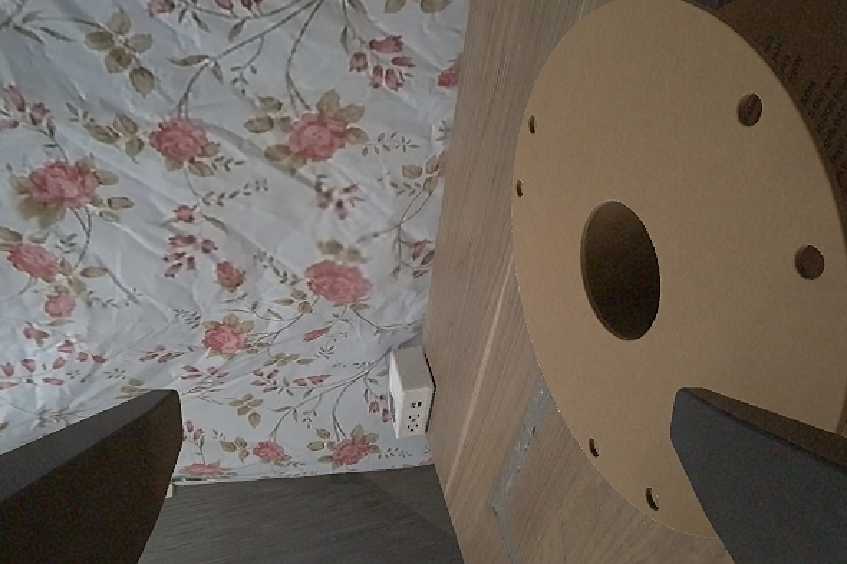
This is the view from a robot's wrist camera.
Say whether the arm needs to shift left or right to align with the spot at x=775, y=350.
Right.
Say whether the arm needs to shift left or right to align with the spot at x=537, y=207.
Right.
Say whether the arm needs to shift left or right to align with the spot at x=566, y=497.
Right.
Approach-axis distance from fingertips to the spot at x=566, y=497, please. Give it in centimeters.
31.5 cm in the pointing direction.
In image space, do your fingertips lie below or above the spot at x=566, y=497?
The fingertips appear above the spot at x=566, y=497 in the picture.
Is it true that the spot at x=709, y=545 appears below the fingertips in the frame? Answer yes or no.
Yes.
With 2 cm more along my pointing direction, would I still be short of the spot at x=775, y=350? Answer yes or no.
Yes.
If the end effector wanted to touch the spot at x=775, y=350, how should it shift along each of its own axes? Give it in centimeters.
It's 10.1 cm to the right, 1.3 cm down and 6.0 cm forward in the gripper's frame.
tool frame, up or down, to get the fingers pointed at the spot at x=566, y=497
Go down.
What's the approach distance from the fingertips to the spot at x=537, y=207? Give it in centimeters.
Around 20.1 cm to go.
